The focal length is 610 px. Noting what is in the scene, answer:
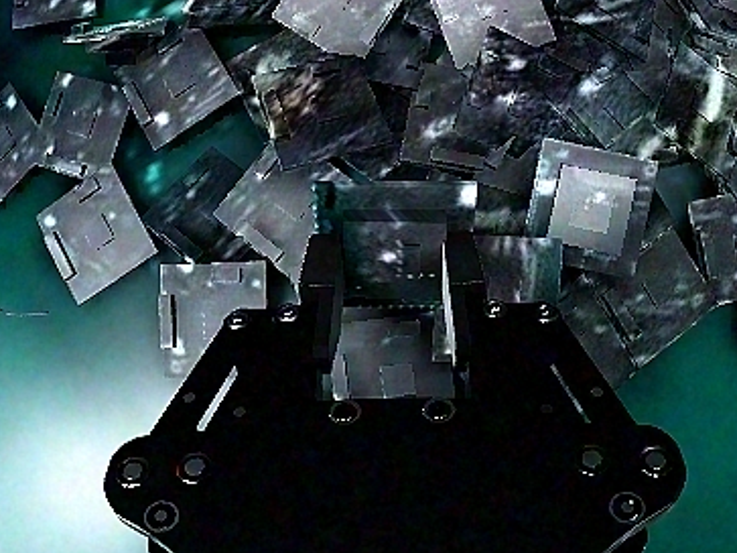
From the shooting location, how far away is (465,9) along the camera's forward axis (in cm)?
19.9

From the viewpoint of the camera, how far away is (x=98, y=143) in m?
0.21

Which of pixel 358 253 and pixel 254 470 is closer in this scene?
pixel 254 470

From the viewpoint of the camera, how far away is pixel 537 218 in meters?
0.18

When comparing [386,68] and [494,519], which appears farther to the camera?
[386,68]

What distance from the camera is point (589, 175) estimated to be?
17.5cm

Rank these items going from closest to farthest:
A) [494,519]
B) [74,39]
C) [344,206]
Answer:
[494,519] → [344,206] → [74,39]

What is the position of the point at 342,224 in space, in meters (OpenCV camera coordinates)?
(-0.006, -0.012, 0.145)

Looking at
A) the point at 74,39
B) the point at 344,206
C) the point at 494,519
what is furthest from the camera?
the point at 74,39

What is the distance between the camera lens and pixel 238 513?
3.28 inches

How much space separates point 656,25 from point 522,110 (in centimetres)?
7.4

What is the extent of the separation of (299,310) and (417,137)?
0.10 m

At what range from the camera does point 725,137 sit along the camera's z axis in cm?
18.7

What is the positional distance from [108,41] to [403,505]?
191 mm

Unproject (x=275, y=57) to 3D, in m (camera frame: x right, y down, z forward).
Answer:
(-0.035, -0.078, 0.208)

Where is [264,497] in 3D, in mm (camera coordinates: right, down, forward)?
(-15, 33, 85)

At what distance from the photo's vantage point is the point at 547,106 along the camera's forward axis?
0.642ft

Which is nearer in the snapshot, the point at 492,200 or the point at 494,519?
the point at 494,519

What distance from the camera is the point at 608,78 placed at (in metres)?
0.19

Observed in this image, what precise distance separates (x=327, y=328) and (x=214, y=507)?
46 mm

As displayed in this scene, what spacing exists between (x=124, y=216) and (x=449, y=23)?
13.6 cm

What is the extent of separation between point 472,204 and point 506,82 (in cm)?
7.2

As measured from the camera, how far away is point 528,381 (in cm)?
10.6
